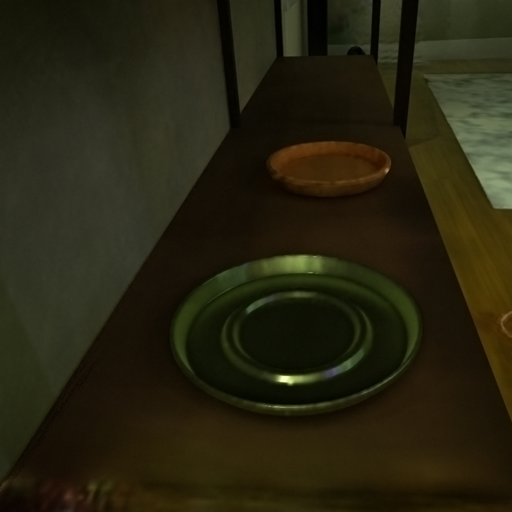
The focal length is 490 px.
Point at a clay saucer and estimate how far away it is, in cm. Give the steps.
Pixel: (325, 160)
Edge pixels: (266, 168), (389, 168)
Size in the image = 389 - 266 = 123 px
Real size ≈ 17.0 cm
Depth = focal length × real size / size in the image = 490 × 17.0 / 123 = 67.7 cm
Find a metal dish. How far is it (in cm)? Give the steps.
Pixel: (235, 349)
Edge pixels: (170, 335), (421, 335)
Size in the image = 421 - 170 = 251 px
Real size ≈ 20.2 cm
Depth = focal length × real size / size in the image = 490 × 20.2 / 251 = 39.4 cm
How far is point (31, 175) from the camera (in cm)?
33.2
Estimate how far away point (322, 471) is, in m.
0.30
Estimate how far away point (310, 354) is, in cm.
38.6
